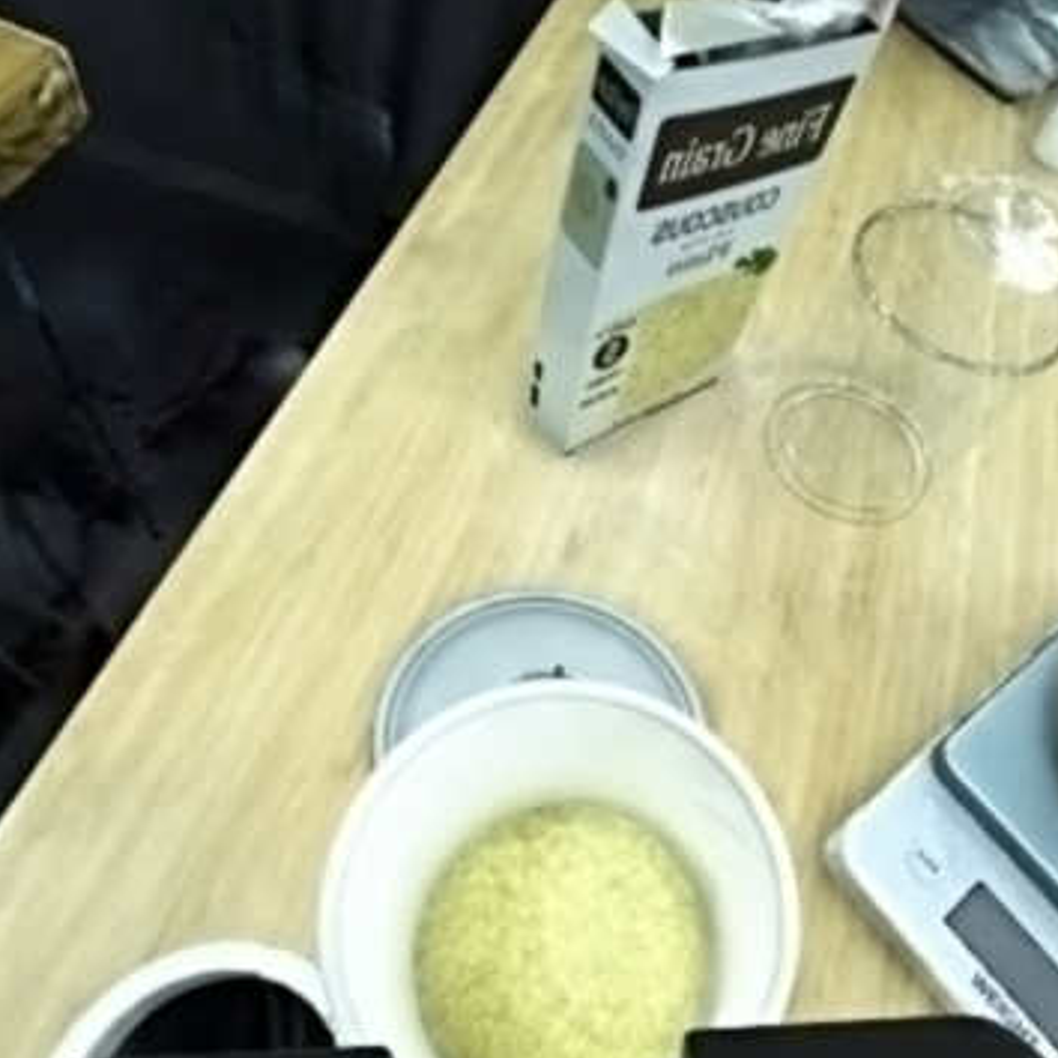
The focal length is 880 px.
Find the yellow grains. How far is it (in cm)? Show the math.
Position in the image: (527, 1017)
Endpoints: (413, 965), (707, 965)
Apparent size = 707 − 413 = 294 px
True size ≈ 6.0 cm
Depth = focal length × true size / apparent size = 880 × 6.0 / 294 = 18.0 cm
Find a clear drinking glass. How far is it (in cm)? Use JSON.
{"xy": [930, 369], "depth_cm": 30.3}
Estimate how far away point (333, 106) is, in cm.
130.9
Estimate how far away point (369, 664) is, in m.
0.317
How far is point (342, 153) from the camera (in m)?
1.374
